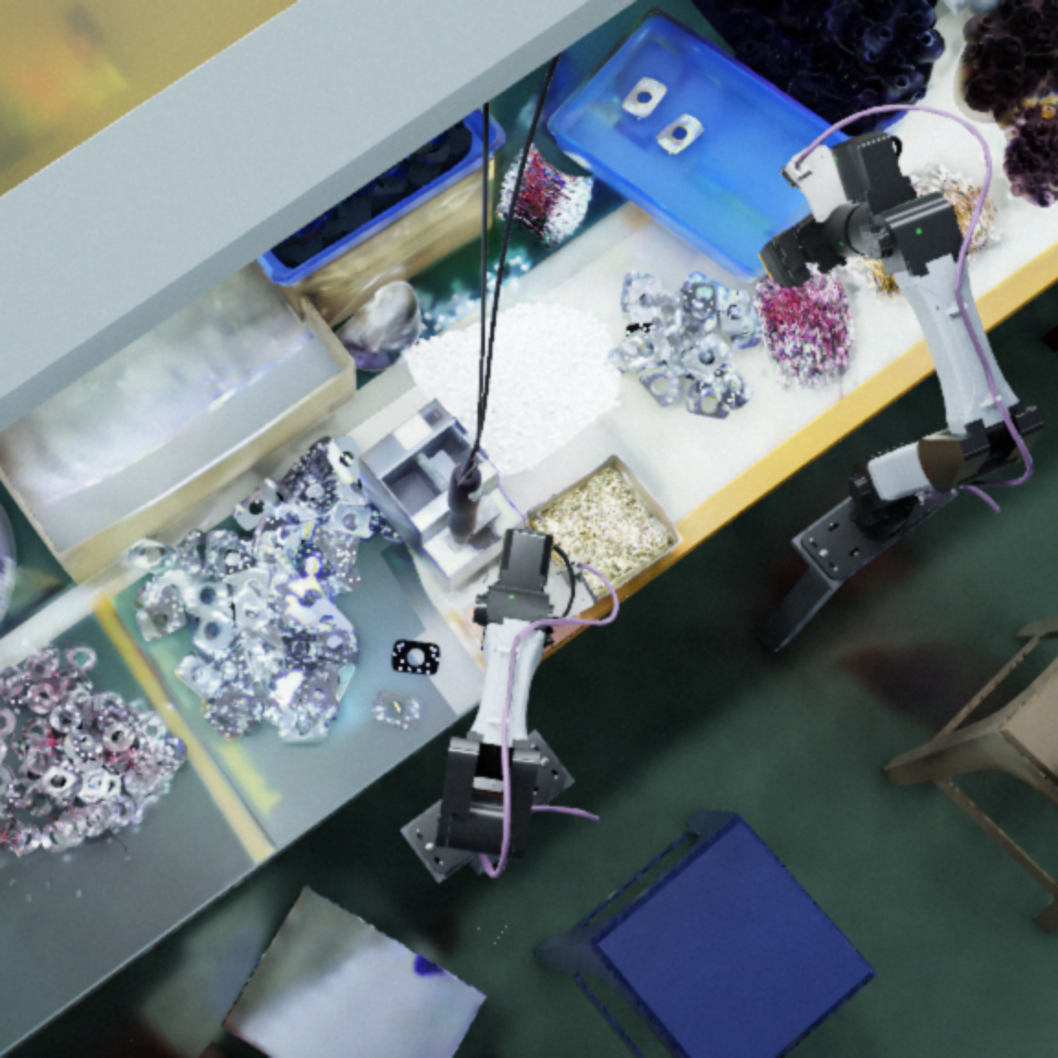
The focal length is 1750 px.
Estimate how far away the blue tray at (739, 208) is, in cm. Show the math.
Real span ≈ 24.1 cm
Opposite edges: (646, 212), (749, 70)
Span in pixels = √((749 − 646)² + (212 − 70)²) = 175 px
Distance from the camera = focal length × real span ÷ span in pixels = 1750 × 24.1 ÷ 175 = 241.0 cm
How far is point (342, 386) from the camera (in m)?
2.240
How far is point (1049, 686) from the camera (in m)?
2.476
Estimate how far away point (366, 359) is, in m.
2.309
